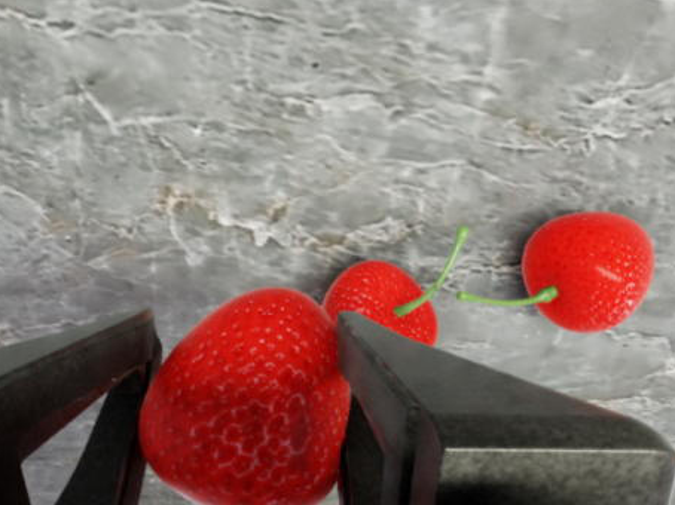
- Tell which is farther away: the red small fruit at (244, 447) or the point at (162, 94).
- The point at (162, 94)
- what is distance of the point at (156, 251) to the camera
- 21.0 centimeters
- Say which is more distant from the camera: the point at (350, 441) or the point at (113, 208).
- The point at (113, 208)
